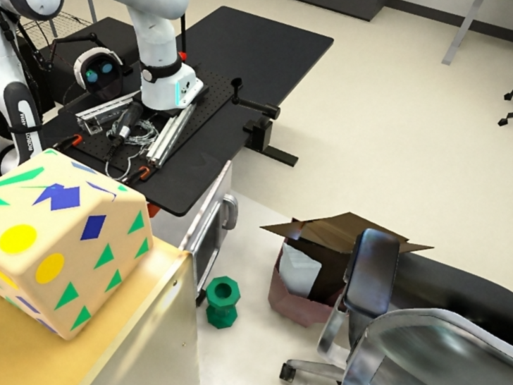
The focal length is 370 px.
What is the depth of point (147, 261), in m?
0.555
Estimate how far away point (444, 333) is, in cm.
53.7
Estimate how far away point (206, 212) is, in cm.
65.3
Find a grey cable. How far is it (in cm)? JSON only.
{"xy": [140, 142], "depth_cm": 113.3}
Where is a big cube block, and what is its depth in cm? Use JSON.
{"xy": [58, 240], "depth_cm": 36.6}
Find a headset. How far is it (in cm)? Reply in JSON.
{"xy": [101, 65], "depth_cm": 125.1}
